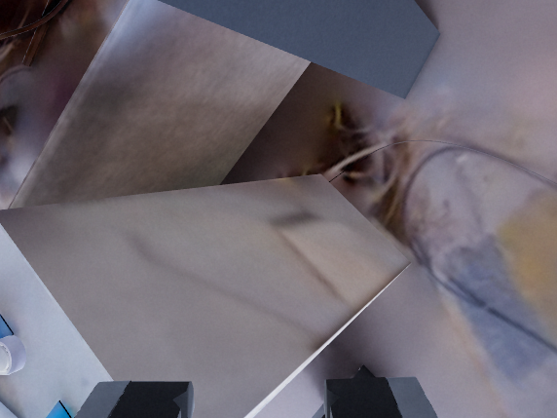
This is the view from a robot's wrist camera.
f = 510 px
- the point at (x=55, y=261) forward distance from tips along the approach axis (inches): 13.1
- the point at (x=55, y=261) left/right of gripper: left
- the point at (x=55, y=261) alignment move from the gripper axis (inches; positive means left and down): [+7.1, +2.8]
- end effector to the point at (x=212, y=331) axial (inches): 14.9
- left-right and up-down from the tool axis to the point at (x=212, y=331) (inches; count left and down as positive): [+2.3, +6.0]
